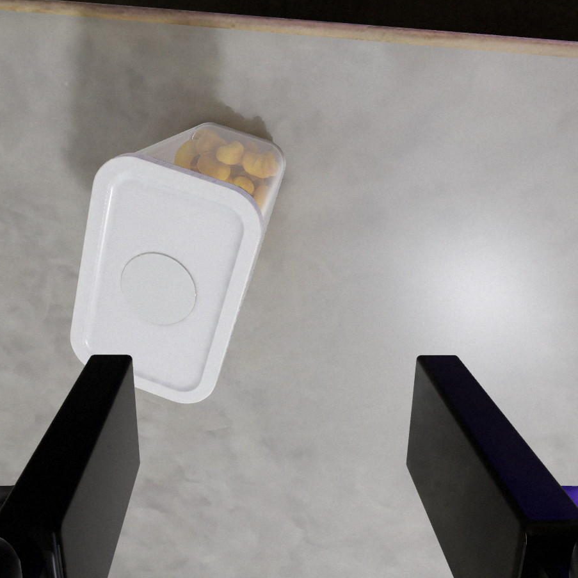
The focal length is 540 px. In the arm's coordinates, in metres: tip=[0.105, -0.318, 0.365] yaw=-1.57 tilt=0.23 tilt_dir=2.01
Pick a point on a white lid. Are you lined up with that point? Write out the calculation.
White lid: pixel (148, 261)
Going straight down, the gripper lands at: (351, 109)
Error right in the image: about -0.114 m
Error up in the image: about -0.075 m
Image right, in the arm's axes = (cos(yaw), sin(yaw)) = (cos(-1.57), sin(-1.57)) = (0.001, -1.000)
Image up, in the arm's axes = (-sin(yaw), cos(yaw)) = (1.000, 0.001)
Move = error right * image right + error up * image up = -0.114 * (0.001, -1.000) + (-0.075) * (1.000, 0.001) = (-0.075, 0.114) m
Goal = tip + move = (0.105, -0.318) + (-0.075, 0.114) = (0.030, -0.204) m
Length of the move = sqrt((-0.075)^2 + 0.114^2) = 0.136 m
Lined up (within 0.02 m)? 0.136 >= 0.02, so no
